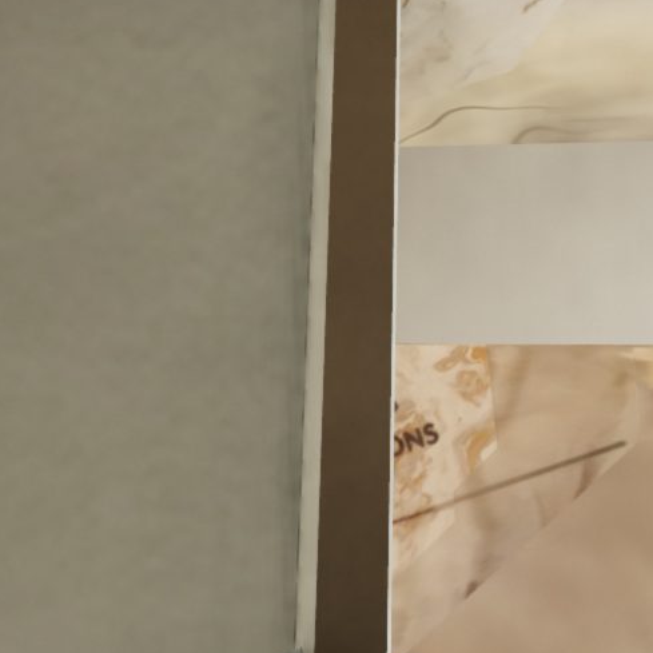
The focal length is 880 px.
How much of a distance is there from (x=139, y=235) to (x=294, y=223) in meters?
0.055

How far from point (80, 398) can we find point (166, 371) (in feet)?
0.098

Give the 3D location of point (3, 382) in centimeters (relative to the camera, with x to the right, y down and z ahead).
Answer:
(-11.0, 1.9, 29.8)

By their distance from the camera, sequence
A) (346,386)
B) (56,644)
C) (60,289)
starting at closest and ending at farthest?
1. (346,386)
2. (56,644)
3. (60,289)

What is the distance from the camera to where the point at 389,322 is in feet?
0.528

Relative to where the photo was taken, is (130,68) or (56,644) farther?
(130,68)

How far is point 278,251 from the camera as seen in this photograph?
1.022ft

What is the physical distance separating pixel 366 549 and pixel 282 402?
0.494 ft

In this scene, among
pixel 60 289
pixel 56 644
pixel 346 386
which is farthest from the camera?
pixel 60 289

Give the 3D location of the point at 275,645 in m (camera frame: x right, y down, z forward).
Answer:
(-0.016, 0.103, 0.286)

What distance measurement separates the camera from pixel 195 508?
0.961ft

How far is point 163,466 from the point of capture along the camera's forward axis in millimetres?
295

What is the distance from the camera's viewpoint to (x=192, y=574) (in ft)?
0.948

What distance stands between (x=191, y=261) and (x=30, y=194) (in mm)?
63

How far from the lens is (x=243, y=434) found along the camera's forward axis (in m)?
0.298

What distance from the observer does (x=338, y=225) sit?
0.538 ft

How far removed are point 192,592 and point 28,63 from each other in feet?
0.650

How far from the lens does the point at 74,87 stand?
1.049 ft

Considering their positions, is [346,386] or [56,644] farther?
[56,644]

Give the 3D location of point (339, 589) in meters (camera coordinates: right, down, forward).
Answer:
(0.002, 0.045, 0.151)

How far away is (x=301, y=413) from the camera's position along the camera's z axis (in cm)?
30.1

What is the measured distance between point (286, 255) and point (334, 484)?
0.545 feet
